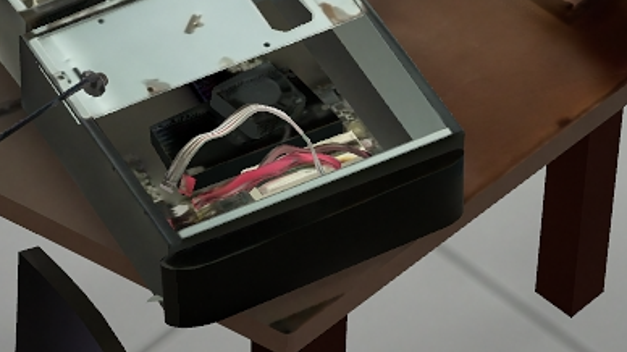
more remote of pixel column 556, row 265 and pixel column 406, row 212	Pixel column 556, row 265.
camera-to-pixel column 338, row 247 distance	262 cm.
distance from camera to pixel column 429, row 162	262 cm.
depth reading for pixel column 199, row 65	266 cm.
pixel column 286, row 170 observed depth	262 cm.
